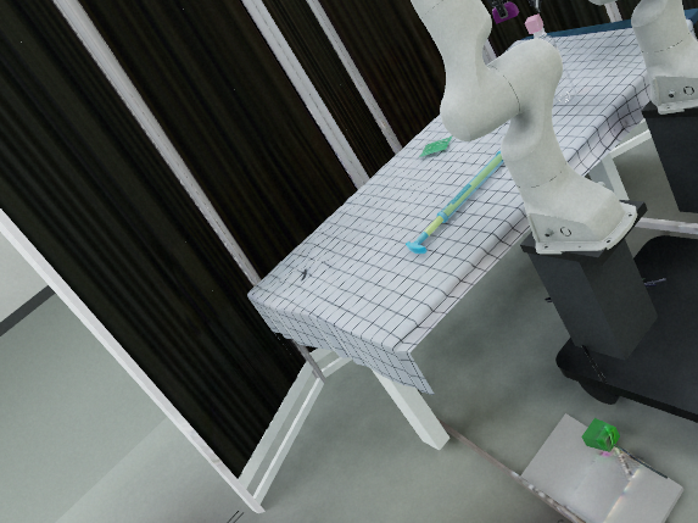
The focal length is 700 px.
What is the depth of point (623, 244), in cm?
149.1
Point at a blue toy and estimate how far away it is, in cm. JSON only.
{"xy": [482, 173], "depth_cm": 181.9}
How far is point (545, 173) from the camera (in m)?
1.362
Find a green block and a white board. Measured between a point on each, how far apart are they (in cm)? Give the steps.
Green block: at (604, 437), depth ≈ 176.1 cm
White board: at (596, 495), depth ≈ 168.7 cm
Gap in the image plane ≈ 12.6 cm
Depth gap = 176.1 - 168.7 = 7.4 cm
Distance = √(gap in the image plane² + depth gap²) = √(12.6² + 7.4²) = 14.6 cm
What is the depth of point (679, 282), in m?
1.931
